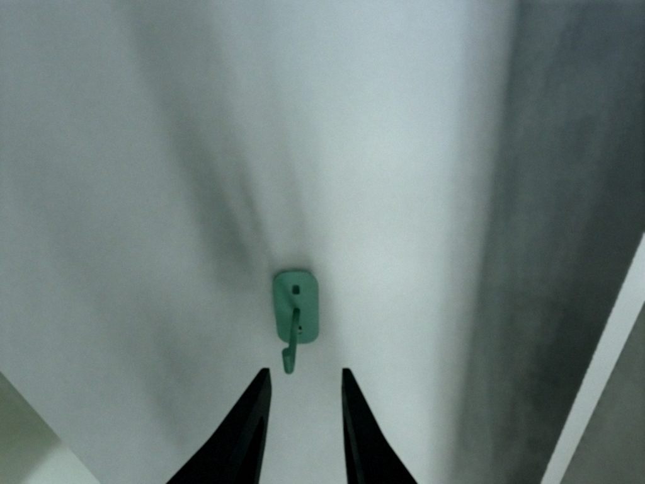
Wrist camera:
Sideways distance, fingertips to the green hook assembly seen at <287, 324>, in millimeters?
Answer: 12 millimetres to the left
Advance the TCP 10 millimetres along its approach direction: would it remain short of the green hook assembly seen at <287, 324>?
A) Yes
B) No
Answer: A
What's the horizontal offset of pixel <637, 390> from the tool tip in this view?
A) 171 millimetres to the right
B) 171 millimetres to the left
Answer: A
